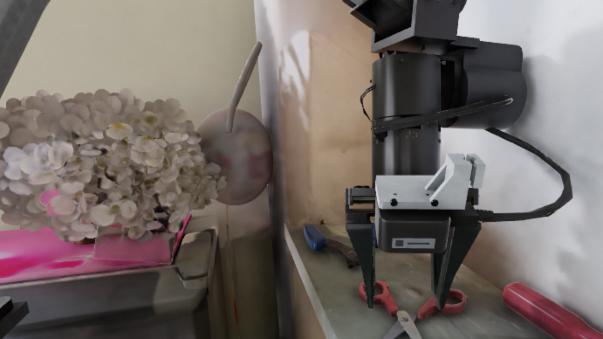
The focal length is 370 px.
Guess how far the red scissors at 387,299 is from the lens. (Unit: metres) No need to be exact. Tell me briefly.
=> From the viewpoint of this photo, the red scissors at 387,299 is 0.34 m away.
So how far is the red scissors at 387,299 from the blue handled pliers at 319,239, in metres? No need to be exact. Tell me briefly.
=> The red scissors at 387,299 and the blue handled pliers at 319,239 are 0.17 m apart.
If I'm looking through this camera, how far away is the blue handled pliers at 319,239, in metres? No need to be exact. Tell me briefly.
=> From the lens, the blue handled pliers at 319,239 is about 0.49 m away.
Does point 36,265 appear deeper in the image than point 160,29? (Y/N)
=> N.
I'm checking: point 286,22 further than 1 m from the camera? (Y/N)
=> N.
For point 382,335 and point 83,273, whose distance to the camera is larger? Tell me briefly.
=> Of point 382,335 and point 83,273, the one sitting further away is point 83,273.
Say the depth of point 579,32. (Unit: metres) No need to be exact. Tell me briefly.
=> In camera coordinates, point 579,32 has a depth of 0.26 m.
